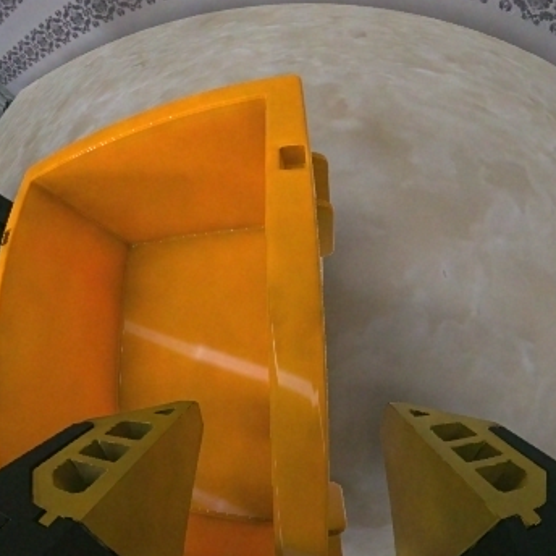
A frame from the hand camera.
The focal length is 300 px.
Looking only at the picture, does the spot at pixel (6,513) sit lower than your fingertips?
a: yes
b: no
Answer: a
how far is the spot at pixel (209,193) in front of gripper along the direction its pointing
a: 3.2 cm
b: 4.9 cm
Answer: b
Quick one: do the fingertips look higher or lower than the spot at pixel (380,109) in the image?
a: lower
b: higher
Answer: a
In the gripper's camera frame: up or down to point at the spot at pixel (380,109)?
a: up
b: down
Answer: a
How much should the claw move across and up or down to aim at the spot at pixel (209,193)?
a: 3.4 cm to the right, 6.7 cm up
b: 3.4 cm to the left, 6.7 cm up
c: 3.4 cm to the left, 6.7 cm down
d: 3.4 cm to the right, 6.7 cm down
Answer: b
